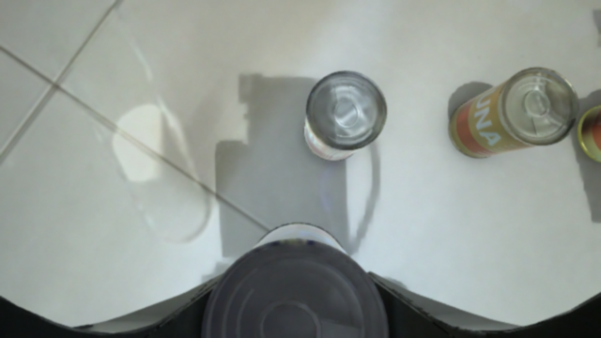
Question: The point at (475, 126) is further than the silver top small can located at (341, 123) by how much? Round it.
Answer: 0.03 m.

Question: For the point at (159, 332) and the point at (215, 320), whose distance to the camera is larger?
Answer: The point at (215, 320).

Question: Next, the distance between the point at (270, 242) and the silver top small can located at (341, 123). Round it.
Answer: 0.14 m.

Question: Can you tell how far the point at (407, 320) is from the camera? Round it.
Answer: 0.09 m.

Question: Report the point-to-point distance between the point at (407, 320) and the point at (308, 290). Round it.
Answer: 0.03 m.

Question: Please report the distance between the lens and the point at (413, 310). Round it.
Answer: 0.08 m.

